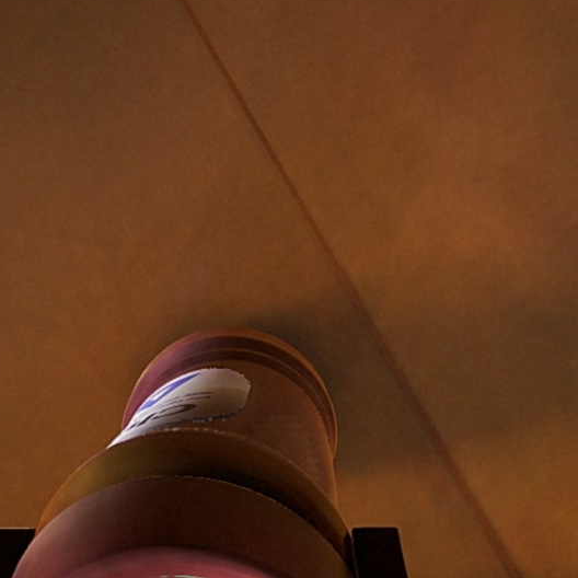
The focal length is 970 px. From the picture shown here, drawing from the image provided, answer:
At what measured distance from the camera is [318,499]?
0.452ft

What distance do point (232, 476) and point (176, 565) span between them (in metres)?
0.026

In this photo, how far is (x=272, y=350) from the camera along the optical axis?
0.653 feet

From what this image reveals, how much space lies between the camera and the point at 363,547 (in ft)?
0.459

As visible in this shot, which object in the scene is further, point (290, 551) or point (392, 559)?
point (392, 559)

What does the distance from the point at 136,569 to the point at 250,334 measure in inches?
4.03

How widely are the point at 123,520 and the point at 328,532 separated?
3.3 centimetres

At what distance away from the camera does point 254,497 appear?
4.82 inches

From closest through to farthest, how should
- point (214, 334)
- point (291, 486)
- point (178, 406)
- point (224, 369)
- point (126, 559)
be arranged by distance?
point (126, 559) → point (291, 486) → point (178, 406) → point (224, 369) → point (214, 334)

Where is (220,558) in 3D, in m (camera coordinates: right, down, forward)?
(-0.007, 0.030, 0.106)

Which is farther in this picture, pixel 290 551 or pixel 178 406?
pixel 178 406

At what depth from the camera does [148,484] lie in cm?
12.2

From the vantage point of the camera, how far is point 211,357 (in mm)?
193

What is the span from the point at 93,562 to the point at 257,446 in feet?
0.128

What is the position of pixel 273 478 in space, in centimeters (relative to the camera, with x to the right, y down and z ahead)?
(-0.2, 2.6, 13.4)

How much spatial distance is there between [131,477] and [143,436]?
0.033 feet

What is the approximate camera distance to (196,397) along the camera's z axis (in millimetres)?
164

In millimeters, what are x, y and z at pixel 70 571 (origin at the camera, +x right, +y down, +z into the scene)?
(-24, 31, 107)

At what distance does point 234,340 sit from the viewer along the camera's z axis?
19.9cm

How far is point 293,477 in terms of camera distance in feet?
0.452

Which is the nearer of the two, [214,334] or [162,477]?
[162,477]

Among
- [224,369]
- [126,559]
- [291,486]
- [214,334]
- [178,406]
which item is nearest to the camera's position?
[126,559]
